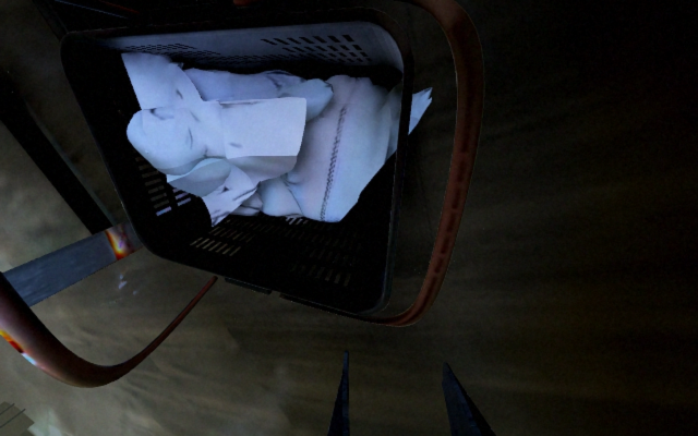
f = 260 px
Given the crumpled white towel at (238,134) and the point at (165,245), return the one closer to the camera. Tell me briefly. Closer: the crumpled white towel at (238,134)
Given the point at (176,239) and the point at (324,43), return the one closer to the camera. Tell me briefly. Closer: the point at (324,43)
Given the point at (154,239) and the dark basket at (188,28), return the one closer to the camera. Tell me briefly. Closer: the dark basket at (188,28)
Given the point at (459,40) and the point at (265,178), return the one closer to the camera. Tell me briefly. Closer: the point at (459,40)
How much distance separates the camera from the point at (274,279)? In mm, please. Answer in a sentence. That's 307 millimeters.
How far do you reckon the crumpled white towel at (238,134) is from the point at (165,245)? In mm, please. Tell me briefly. ~205 millimeters
